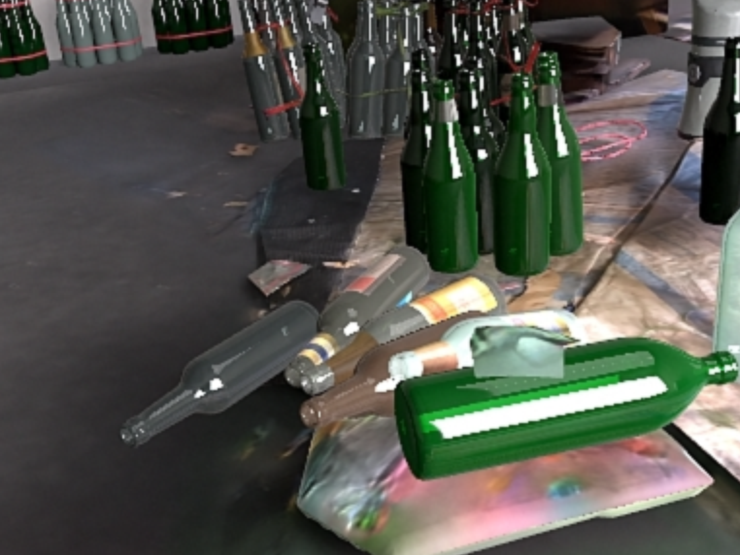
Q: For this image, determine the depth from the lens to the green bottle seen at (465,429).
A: 2.5 feet
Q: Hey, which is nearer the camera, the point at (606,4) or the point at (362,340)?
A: the point at (362,340)
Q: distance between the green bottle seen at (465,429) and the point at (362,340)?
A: 0.8 feet
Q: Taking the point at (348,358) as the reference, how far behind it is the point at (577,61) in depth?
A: 3.7 feet
